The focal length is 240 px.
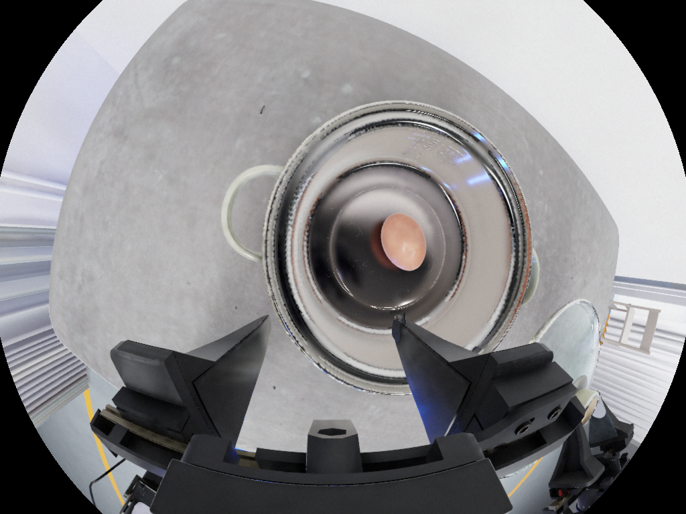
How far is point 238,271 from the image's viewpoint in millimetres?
274

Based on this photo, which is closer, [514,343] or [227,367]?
[227,367]

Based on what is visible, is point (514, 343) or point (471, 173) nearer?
point (471, 173)

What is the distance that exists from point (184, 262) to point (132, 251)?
0.308ft

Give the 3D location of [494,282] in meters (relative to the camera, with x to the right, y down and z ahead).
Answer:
(0.152, 0.026, 0.210)

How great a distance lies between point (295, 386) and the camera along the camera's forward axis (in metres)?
0.291

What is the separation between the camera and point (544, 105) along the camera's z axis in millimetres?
297

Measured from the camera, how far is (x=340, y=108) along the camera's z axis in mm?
282

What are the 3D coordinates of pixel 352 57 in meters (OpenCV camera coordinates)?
(0.015, -0.301, 0.280)

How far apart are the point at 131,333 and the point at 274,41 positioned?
494 millimetres

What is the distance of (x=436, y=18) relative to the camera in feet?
0.788

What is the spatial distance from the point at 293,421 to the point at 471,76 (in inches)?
25.57

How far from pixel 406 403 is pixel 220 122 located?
485mm

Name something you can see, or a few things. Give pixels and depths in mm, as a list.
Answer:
- brown egg [399,232]: 211 mm

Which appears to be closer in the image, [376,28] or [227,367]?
[227,367]

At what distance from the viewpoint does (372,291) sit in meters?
0.249

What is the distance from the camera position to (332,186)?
0.789 ft

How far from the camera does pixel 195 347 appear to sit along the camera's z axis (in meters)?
0.268
